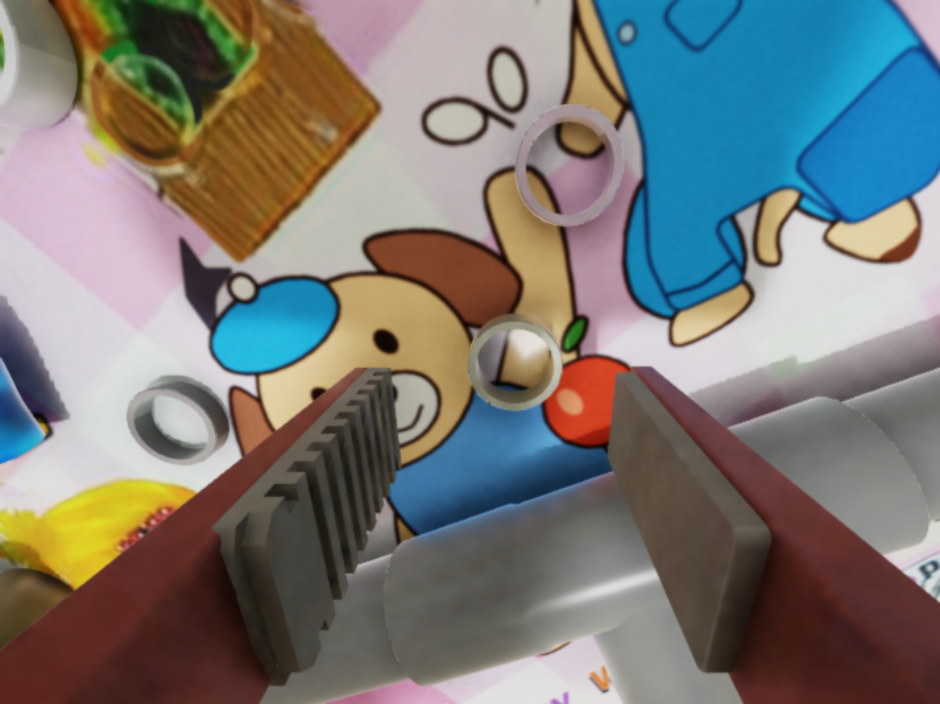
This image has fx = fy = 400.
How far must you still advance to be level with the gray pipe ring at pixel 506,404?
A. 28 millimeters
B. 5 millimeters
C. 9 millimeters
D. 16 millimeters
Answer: A
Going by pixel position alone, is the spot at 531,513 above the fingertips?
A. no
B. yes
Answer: A
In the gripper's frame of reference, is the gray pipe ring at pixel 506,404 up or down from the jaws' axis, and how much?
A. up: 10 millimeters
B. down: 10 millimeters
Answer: B
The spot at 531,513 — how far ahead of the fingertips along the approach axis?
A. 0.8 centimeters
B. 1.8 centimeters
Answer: B
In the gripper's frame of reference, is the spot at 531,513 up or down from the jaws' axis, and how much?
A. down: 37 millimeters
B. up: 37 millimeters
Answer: A
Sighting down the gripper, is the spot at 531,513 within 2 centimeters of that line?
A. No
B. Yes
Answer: A
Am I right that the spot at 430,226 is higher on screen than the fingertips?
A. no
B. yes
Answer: B
